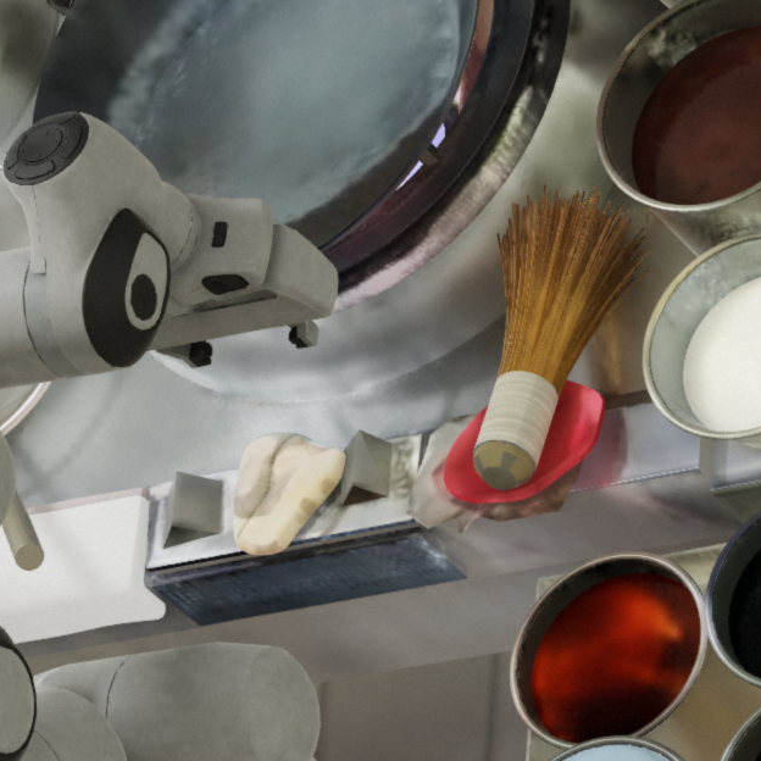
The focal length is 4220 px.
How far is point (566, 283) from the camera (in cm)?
328.1
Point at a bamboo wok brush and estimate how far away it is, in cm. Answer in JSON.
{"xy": [560, 251], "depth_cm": 330.7}
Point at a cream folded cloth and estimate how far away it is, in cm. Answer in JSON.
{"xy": [270, 517], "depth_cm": 334.1}
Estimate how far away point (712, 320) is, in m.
3.183
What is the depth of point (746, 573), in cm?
305.6
